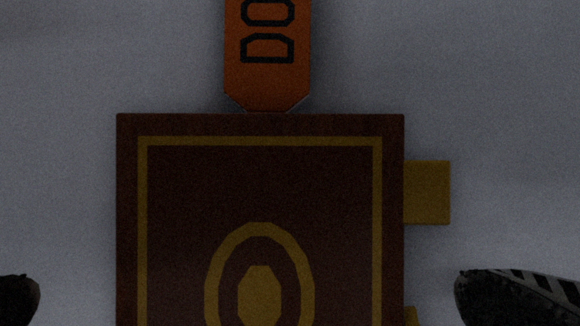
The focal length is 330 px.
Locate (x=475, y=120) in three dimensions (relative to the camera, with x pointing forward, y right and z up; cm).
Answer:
(9.7, 5.6, 1.3)

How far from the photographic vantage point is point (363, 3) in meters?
0.098

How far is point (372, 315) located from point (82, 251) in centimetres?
8.5

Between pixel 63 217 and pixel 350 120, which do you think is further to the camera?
pixel 63 217

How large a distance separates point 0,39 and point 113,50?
34mm

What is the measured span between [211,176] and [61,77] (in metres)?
0.066

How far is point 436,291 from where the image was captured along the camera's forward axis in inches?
3.82

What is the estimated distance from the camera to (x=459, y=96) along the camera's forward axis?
98mm

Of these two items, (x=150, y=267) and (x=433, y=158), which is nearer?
(x=150, y=267)

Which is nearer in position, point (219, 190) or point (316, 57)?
point (219, 190)

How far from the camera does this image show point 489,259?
97 mm

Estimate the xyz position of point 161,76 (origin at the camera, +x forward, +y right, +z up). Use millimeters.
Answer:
(99, -39, 26)

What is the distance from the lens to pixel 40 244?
98 mm

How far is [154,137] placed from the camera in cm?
7.0

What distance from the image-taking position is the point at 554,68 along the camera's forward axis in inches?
3.83

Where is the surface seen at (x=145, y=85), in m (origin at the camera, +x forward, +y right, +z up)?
(0.099, -0.043, 0.023)

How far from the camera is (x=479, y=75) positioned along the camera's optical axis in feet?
0.320

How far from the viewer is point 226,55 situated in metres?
0.083

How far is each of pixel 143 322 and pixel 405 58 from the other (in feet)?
0.319

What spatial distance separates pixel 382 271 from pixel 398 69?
6.0 centimetres
